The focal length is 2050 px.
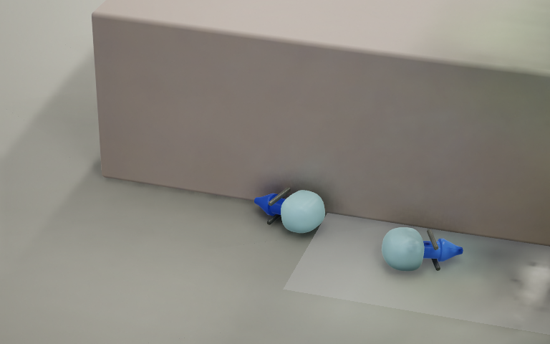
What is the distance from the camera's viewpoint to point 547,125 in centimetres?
58.3

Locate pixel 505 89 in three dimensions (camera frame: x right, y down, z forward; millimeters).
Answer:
(66, -23, 581)

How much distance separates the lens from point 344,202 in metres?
0.617

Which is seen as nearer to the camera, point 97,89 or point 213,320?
point 213,320

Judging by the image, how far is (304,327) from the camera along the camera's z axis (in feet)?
1.871

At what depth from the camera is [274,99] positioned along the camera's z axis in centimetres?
60.7

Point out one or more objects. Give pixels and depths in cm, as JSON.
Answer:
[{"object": "pale rounded knob", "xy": [406, 248], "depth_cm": 58.8}]

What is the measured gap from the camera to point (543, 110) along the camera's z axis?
22.89 inches

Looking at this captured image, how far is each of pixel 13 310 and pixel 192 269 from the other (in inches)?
2.12

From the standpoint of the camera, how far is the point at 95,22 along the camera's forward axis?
61.4cm

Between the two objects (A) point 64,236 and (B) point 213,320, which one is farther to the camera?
(A) point 64,236

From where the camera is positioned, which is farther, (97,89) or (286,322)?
(97,89)

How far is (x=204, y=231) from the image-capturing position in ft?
2.015

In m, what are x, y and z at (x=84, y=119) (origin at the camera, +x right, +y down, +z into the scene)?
(-0.063, -0.017, 0.676)

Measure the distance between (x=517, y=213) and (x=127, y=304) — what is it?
4.62 inches

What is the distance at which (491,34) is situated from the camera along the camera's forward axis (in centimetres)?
59.6

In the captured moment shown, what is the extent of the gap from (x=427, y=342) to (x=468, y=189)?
59 mm

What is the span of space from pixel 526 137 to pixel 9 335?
0.515 ft
